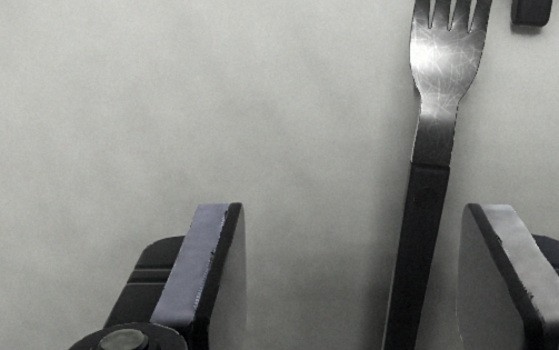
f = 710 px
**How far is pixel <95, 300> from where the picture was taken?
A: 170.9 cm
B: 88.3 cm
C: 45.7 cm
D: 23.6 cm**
D

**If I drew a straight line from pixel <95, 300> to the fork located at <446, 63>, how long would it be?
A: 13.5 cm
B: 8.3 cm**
A

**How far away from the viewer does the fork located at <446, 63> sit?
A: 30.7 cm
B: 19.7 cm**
B

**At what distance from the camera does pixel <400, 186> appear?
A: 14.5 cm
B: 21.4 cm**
B

